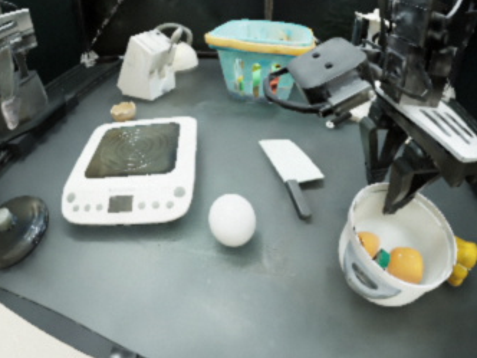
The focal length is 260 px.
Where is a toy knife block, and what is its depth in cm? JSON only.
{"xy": [138, 56], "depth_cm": 43.3}
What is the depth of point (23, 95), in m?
0.37
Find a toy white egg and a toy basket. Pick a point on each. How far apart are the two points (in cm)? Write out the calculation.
Toy white egg: at (236, 230), depth: about 22.3 cm
Toy basket: at (270, 52), depth: about 35.9 cm
Gap across the image: about 25.1 cm
Depth gap = 35.9 - 22.3 = 13.6 cm
Total distance = sqrt(gap across the image^2 + depth gap^2) = sqrt(25.1^2 + 13.6^2) = 28.5 cm
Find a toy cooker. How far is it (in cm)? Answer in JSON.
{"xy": [122, 176], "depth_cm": 28.1}
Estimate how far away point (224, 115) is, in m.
0.44
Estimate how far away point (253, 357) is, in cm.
17.4
